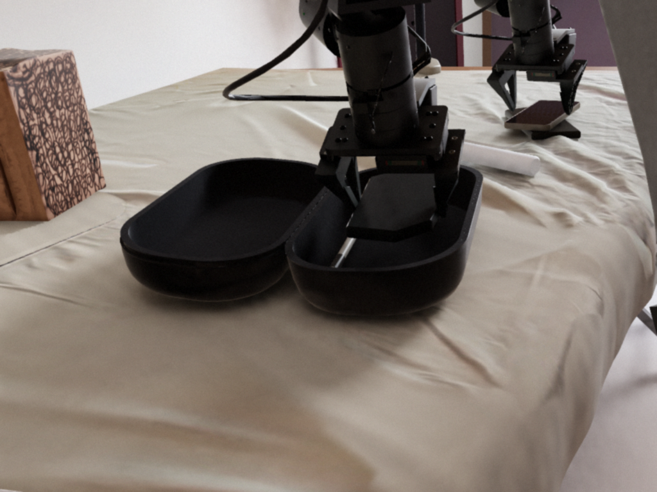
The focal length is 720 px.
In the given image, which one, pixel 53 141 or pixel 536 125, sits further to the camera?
pixel 536 125

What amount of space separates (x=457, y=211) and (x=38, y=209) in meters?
0.541

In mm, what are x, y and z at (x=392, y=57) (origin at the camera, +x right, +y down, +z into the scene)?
(50, -147, 560)

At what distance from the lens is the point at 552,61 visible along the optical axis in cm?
105.9

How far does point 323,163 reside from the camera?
66.3 centimetres

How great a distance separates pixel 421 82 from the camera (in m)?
0.665

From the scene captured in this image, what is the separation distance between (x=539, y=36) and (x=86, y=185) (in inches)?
27.02

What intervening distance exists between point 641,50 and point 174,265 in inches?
17.77

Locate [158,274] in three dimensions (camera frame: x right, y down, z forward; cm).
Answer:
(-15.5, 2.6, 65.5)

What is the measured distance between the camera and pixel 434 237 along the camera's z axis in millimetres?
755

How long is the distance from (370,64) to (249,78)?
0.096 m

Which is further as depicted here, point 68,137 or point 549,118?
point 549,118

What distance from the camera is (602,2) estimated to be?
308 mm

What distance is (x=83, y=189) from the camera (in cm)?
101.6

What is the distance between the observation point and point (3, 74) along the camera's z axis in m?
0.869

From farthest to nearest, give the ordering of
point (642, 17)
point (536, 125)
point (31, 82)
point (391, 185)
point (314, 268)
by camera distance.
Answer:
point (536, 125) > point (31, 82) > point (391, 185) > point (314, 268) > point (642, 17)

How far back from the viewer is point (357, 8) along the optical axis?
541 mm
